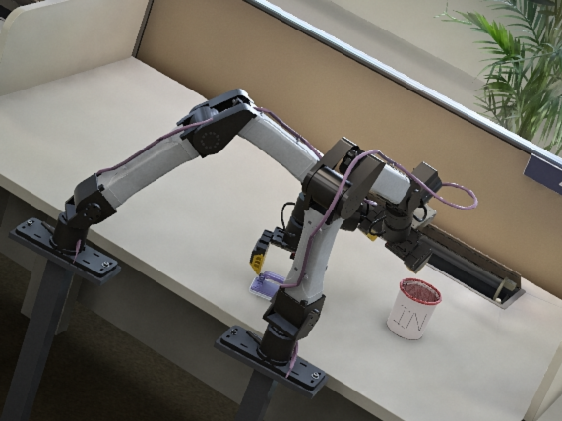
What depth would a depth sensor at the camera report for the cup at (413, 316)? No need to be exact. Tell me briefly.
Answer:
That's 3.1m.
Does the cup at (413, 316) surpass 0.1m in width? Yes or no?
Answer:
no
